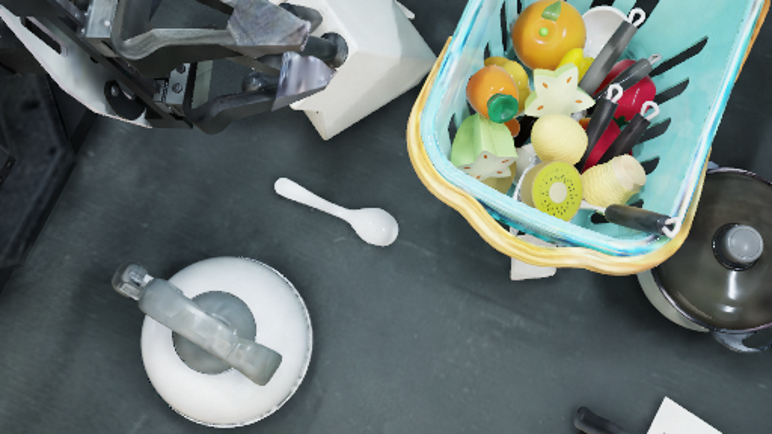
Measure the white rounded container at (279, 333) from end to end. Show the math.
Physical size ≈ 12.1 cm
Endpoints: (140, 346), (313, 337)
Size in the image = √((313 - 140)² + (346 - 337)²) = 173 px
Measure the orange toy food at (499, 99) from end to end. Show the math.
Physical size ≈ 4.4 cm
Endpoints: (473, 74), (515, 115)
Size in the image = √((515 - 473)² + (115 - 74)²) = 59 px
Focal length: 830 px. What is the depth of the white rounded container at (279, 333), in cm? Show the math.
Distance from the camera = focal length × physical size / size in the image = 830 × 12.1 / 173 = 58.1 cm
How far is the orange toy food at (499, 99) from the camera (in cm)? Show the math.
Distance from the camera = focal length × physical size / size in the image = 830 × 4.4 / 59 = 61.9 cm
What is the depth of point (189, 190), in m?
0.651
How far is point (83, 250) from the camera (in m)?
0.638
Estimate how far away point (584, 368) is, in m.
0.631
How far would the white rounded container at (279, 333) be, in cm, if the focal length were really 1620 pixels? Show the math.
Distance from the camera = focal length × physical size / size in the image = 1620 × 12.1 / 173 = 113.3 cm
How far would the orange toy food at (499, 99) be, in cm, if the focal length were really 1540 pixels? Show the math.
Distance from the camera = focal length × physical size / size in the image = 1540 × 4.4 / 59 = 114.8 cm
